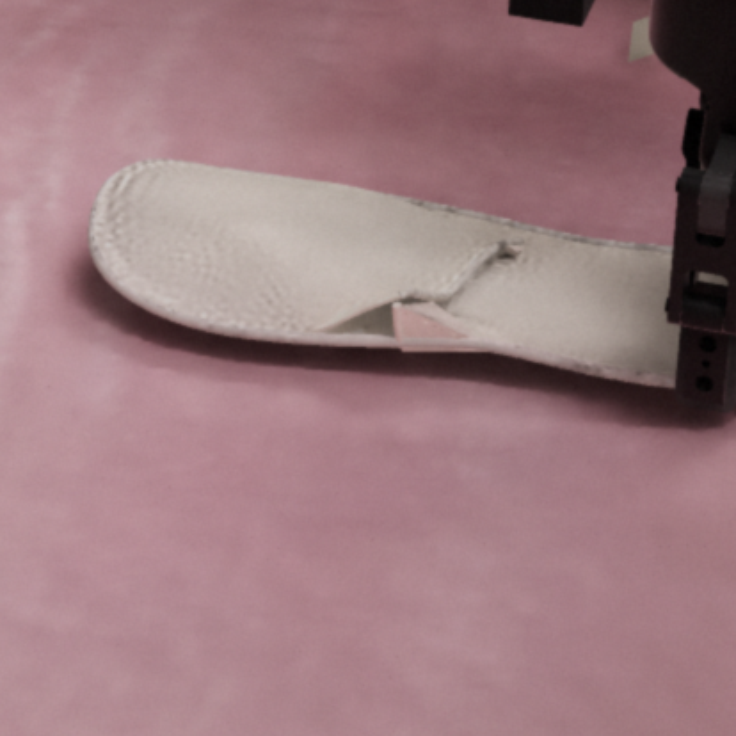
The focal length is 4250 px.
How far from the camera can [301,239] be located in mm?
1515

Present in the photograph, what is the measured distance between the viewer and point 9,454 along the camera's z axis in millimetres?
1448

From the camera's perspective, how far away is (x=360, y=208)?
1.549m

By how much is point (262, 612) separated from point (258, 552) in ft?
0.110

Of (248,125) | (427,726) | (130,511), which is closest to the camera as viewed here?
(427,726)

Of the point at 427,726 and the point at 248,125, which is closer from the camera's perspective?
the point at 427,726

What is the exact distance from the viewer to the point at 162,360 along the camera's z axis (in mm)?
1501

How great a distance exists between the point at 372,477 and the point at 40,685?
160mm

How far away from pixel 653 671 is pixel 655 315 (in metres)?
0.190

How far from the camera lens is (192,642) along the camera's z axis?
1.362 metres

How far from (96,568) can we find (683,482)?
205 millimetres

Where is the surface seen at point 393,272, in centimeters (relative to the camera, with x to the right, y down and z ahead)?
(0.9, -3.4, 151.3)

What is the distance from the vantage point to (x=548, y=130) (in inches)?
64.82

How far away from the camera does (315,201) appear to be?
1548 millimetres

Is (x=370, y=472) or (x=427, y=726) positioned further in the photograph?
(x=370, y=472)

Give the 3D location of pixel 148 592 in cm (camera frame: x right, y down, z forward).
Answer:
(-7.1, 7.3, 138.4)

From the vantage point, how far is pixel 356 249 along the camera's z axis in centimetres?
151.9
